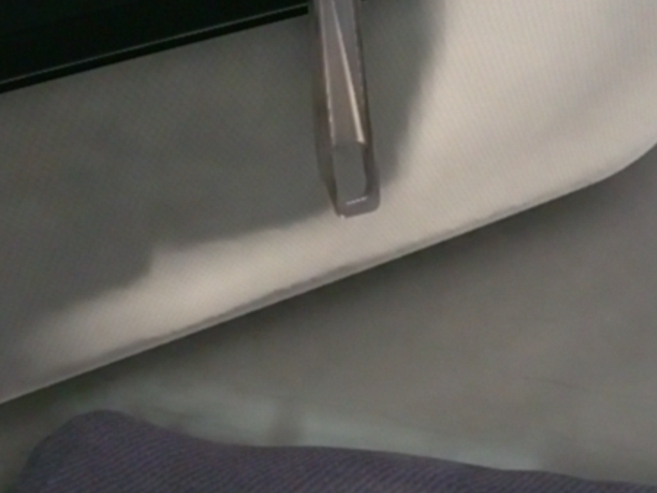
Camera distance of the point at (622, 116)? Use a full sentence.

The point at (622, 116) has a depth from the camera of 16.1 cm.

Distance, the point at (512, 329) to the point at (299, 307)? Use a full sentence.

The distance from the point at (512, 329) to the point at (299, 307) is 4.8 cm.

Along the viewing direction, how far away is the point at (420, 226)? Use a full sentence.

From the viewpoint of this photo, the point at (420, 226) is 15.6 cm away.

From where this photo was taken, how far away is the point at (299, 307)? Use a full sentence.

The point at (299, 307) lies at roughly 17.5 cm from the camera.

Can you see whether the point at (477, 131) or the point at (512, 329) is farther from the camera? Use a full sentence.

Measured from the camera, the farther of the point at (477, 131) and the point at (512, 329) is the point at (512, 329).

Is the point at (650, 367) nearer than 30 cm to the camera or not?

yes

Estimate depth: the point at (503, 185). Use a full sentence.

From the viewpoint of this photo, the point at (503, 185) is 15.9 cm away.

